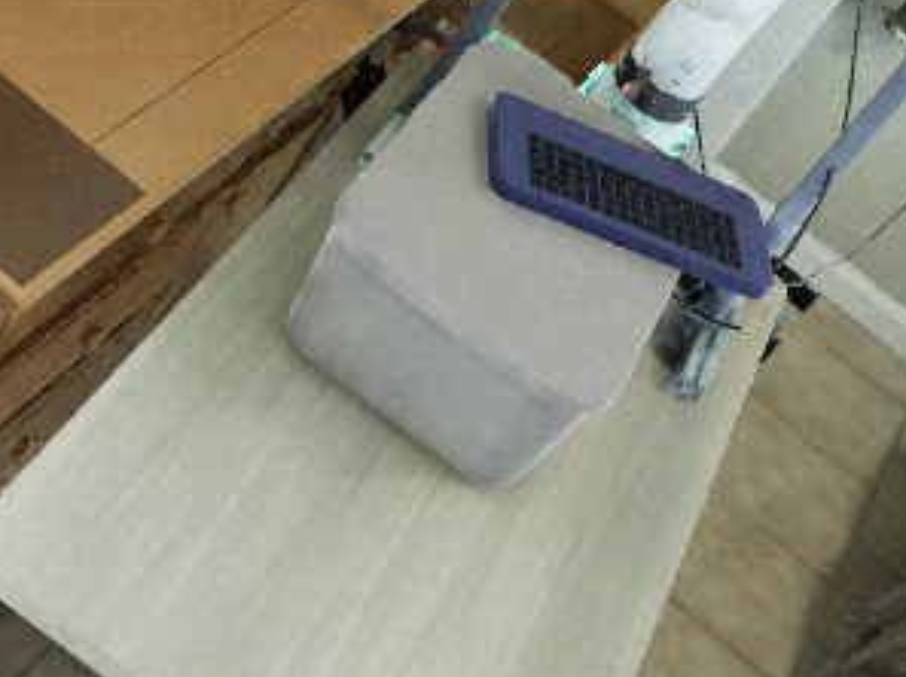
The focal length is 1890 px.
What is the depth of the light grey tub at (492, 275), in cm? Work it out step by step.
Real span: about 35.5 cm
Edges: (365, 167), (633, 363)
Span in the image = sqrt((633 - 365)^2 + (363 - 167)^2) = 332 px
Distance = focal length * real span / span in the image = 1890 * 35.5 / 332 = 202.1 cm
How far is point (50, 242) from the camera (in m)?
1.797
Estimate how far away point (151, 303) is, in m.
2.568
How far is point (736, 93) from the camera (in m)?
3.961
